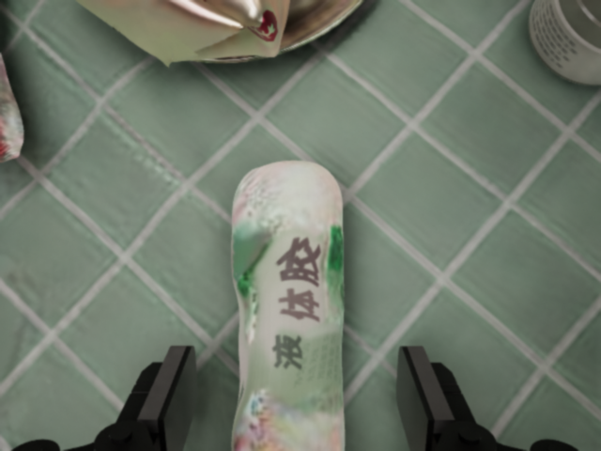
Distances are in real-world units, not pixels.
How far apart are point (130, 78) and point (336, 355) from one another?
132 mm

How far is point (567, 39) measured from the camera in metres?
0.19

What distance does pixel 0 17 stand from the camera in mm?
211

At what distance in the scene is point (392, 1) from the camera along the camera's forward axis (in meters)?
0.21

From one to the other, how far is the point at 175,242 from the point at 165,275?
0.01 meters

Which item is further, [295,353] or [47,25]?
[47,25]

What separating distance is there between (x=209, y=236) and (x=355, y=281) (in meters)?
0.06

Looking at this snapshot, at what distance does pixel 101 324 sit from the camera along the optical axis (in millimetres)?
193

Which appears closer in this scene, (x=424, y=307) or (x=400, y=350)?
(x=400, y=350)

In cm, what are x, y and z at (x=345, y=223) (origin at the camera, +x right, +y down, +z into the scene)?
(1.7, -0.1, 19.8)

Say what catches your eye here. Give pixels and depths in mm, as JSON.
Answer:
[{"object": "white green bottle", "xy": [279, 341], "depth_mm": 157}]

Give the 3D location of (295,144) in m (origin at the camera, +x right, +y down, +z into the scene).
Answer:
(-0.002, -0.032, 0.205)

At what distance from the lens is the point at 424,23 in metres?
0.21

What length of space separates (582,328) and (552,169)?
0.06 metres

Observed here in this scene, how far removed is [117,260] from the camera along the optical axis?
19.7 centimetres

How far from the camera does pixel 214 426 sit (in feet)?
0.61

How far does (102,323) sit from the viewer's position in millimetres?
193

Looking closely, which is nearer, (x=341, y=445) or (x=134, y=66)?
(x=341, y=445)
